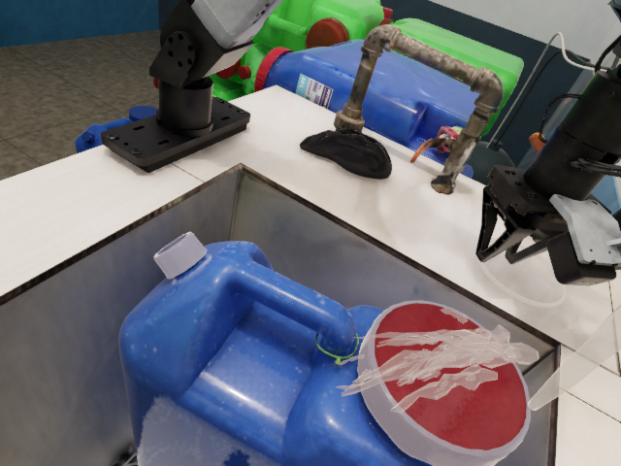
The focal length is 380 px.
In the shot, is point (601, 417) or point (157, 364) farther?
point (601, 417)

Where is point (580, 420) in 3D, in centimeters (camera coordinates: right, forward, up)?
(23.1, 32.7, -16.0)

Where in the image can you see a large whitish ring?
(382, 401)

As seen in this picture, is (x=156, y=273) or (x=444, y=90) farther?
(x=444, y=90)

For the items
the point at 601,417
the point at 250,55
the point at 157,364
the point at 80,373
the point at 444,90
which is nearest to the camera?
the point at 157,364

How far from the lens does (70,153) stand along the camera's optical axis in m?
1.828

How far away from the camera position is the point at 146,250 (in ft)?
1.346

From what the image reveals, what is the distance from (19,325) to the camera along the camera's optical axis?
31.3 cm

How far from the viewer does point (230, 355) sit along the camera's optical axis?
33.2cm

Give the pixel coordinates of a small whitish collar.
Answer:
[191, 248]

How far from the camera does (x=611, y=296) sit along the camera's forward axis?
473mm

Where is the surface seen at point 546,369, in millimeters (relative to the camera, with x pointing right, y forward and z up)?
(239, 389, -138)

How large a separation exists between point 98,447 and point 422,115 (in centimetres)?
68.9

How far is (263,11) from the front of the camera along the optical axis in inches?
14.65

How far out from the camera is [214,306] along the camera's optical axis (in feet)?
0.996

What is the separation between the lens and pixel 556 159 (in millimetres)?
342

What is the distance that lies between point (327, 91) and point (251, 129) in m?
0.195

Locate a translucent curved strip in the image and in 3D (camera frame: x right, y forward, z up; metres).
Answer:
[562,301], at (0.286, 0.436, -0.078)

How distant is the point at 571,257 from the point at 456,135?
1.135 ft

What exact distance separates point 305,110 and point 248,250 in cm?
40.8
